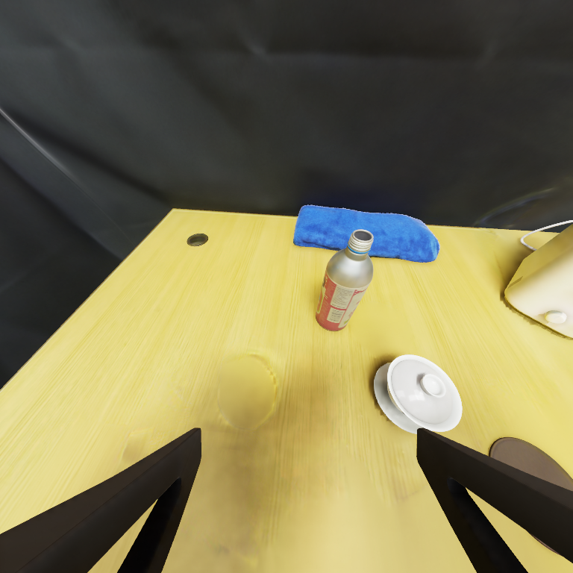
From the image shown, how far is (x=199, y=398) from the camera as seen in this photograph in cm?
28.4

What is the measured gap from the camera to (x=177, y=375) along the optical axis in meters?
0.30

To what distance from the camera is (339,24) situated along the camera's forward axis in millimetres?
268

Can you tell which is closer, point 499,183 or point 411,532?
point 411,532

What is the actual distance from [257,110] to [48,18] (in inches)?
14.29

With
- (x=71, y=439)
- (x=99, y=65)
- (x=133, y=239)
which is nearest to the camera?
(x=71, y=439)

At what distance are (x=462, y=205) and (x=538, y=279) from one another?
11.61 inches

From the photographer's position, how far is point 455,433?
25.9 centimetres

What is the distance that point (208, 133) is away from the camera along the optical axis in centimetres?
43.3

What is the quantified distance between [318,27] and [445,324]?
538mm

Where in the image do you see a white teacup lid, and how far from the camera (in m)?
(426, 385), 0.227 m

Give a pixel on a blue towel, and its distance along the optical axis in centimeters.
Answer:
(395, 238), 47.6 centimeters

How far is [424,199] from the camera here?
53.2cm

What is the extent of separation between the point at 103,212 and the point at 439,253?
1.04 m

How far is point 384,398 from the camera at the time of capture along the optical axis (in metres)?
0.27

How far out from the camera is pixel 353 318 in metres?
0.37

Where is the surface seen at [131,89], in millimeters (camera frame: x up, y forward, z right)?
(404, 379, -317)

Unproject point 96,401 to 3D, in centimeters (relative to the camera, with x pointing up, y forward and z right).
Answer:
(-17.5, 28.1, -28.8)

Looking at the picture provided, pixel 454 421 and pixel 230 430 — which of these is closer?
pixel 454 421

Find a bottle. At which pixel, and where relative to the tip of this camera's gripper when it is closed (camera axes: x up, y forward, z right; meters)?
(331, 315), offset (0.015, 0.234, 0.067)
